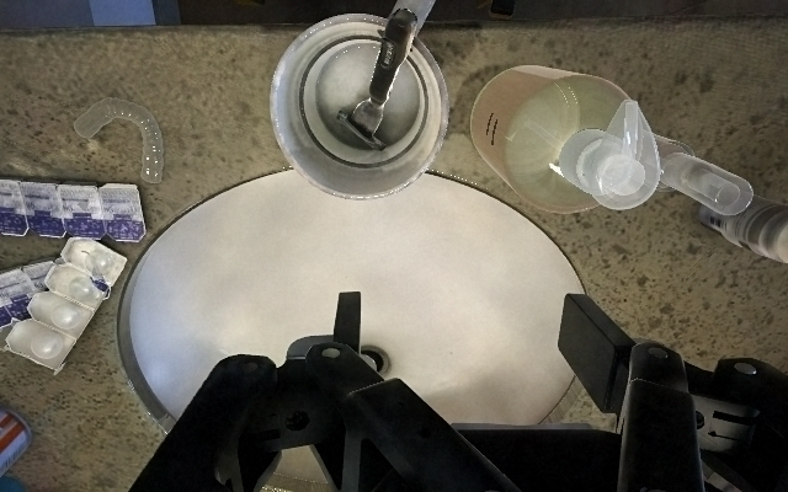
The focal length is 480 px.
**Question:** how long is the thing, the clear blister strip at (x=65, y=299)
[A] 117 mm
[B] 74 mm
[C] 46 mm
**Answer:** A

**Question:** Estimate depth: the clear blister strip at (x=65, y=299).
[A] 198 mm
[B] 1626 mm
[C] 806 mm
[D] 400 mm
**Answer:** D

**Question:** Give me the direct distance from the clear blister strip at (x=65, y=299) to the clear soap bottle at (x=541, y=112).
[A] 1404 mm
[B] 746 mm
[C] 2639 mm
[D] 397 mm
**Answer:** D

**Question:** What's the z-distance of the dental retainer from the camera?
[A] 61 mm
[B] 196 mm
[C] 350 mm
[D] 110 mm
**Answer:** C

